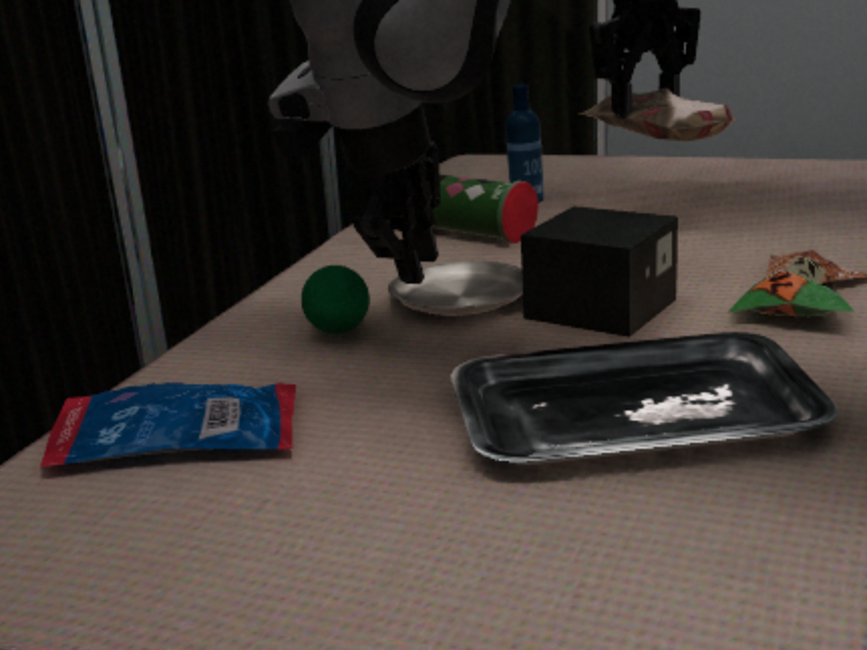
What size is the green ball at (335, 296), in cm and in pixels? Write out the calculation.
Actual size ≈ 6.2 cm
Edges: (335, 265), (335, 333)
Size in the image = 333 − 265 = 68 px
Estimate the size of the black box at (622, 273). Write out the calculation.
Actual size ≈ 15.0 cm
Edges: (521, 263), (677, 279)
Size in the image = √((677 − 521)² + (279 − 263)²) = 157 px
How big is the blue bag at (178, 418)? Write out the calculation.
Actual size ≈ 19.2 cm
Edges: (52, 428), (293, 410)
Size in the image = √((293 − 52)² + (428 − 410)²) = 242 px
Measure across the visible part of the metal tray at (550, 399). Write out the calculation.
Actual size ≈ 26.3 cm
Edges: (462, 415), (812, 380)
Size in the image = √((812 − 462)² + (415 − 380)²) = 352 px
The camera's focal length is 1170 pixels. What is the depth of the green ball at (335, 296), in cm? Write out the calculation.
Distance from the camera = focal length × actual size ÷ size in the image = 1170 × 6.2 ÷ 68 = 106.7 cm
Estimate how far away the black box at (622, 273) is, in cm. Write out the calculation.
Distance from the camera = focal length × actual size ÷ size in the image = 1170 × 15.0 ÷ 157 = 111.8 cm
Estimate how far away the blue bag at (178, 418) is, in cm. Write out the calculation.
Distance from the camera = focal length × actual size ÷ size in the image = 1170 × 19.2 ÷ 242 = 92.8 cm
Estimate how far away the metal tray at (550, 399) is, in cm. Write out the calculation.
Distance from the camera = focal length × actual size ÷ size in the image = 1170 × 26.3 ÷ 352 = 87.4 cm
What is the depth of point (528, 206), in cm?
132.0
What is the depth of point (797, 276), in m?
1.039
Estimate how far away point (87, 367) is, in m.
1.272
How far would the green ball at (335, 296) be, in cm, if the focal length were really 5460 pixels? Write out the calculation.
Distance from the camera = focal length × actual size ÷ size in the image = 5460 × 6.2 ÷ 68 = 497.8 cm
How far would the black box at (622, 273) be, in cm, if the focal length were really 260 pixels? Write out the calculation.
Distance from the camera = focal length × actual size ÷ size in the image = 260 × 15.0 ÷ 157 = 24.8 cm
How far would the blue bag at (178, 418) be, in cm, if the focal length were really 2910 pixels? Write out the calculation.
Distance from the camera = focal length × actual size ÷ size in the image = 2910 × 19.2 ÷ 242 = 230.9 cm
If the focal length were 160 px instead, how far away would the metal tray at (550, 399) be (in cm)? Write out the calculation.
Distance from the camera = focal length × actual size ÷ size in the image = 160 × 26.3 ÷ 352 = 12.0 cm
